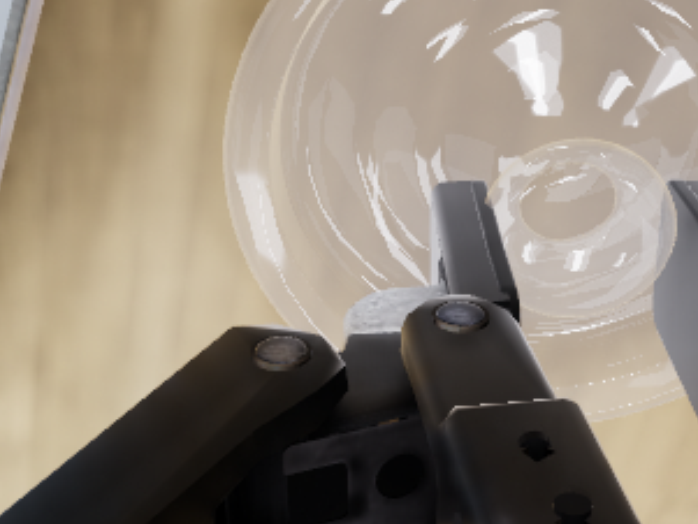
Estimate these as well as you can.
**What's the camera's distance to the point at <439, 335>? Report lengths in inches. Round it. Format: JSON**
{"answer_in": 5}

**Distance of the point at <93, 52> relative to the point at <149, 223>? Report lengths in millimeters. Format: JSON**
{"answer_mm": 29}

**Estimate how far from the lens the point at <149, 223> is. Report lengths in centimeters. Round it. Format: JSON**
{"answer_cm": 19}

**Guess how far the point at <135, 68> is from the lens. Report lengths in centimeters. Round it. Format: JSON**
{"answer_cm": 18}

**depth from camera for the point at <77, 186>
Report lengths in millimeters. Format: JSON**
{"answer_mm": 188}

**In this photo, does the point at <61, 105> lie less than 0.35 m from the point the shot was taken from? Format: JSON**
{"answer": true}

